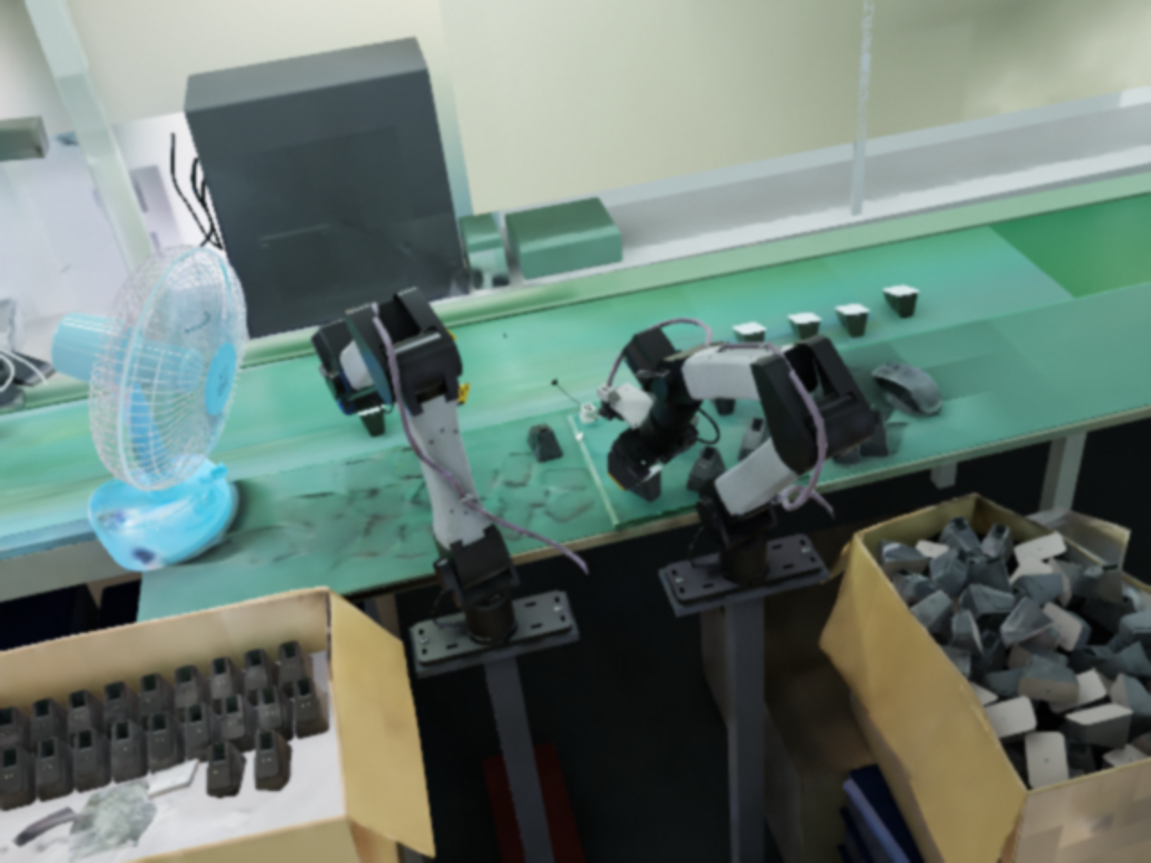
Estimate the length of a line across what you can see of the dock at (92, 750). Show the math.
Actual size ≈ 7.0 cm
Edge pixels: (92, 728), (92, 789)
Apparent size = 789 − 728 = 61 px
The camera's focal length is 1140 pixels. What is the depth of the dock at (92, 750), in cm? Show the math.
Distance = focal length × actual size / apparent size = 1140 × 7.0 / 61 = 130.8 cm
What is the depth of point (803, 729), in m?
1.801
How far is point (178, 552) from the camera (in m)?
1.643
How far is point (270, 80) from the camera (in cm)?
194.5
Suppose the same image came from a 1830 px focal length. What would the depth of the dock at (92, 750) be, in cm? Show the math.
Distance = focal length × actual size / apparent size = 1830 × 7.0 / 61 = 210.0 cm
